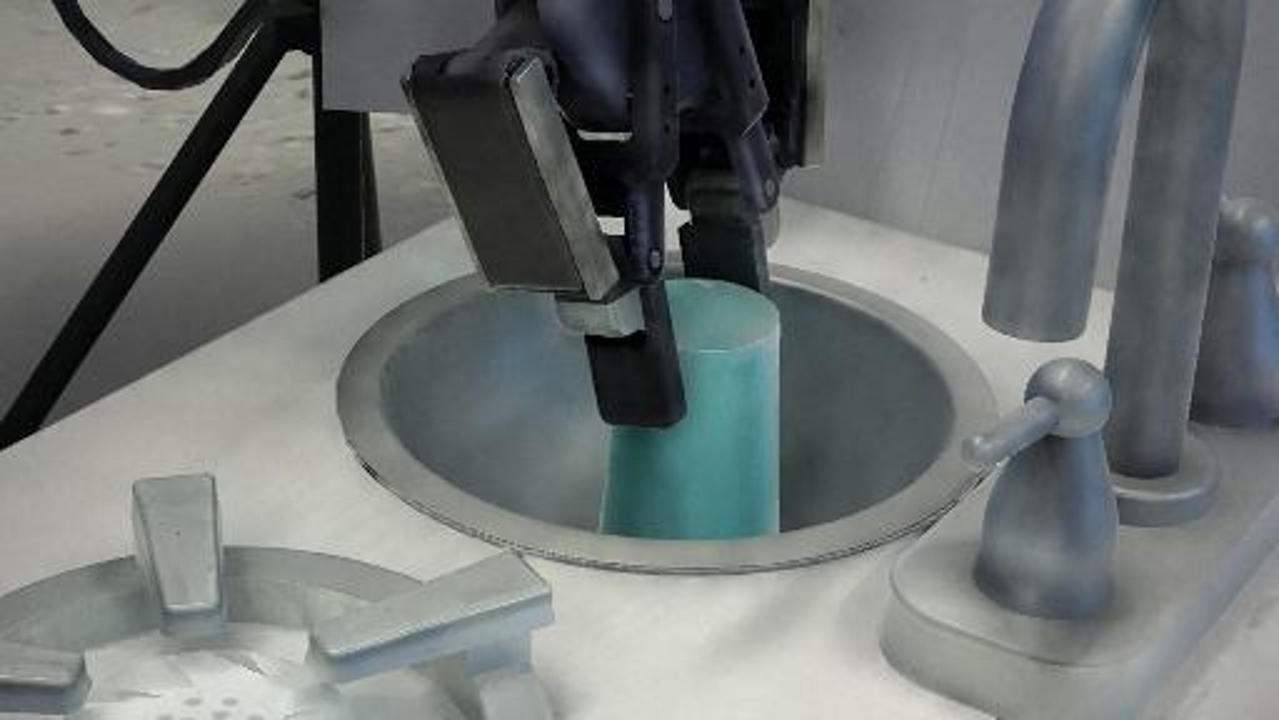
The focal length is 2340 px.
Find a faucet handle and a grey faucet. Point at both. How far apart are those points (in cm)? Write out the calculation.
Faucet handle: pixel (1020, 553), depth ≈ 47.2 cm
Grey faucet: pixel (1145, 433), depth ≈ 50.8 cm
Offset across the image ≈ 4.0 cm
Depth offset = 50.8 − 47.2 = 3.6 cm
Distance = √(offset across the image² + depth offset²) = √(4.0² + 3.6²) = 5.4 cm
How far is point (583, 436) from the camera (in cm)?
64.9
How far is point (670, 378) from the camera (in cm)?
55.6
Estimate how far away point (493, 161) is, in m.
0.509
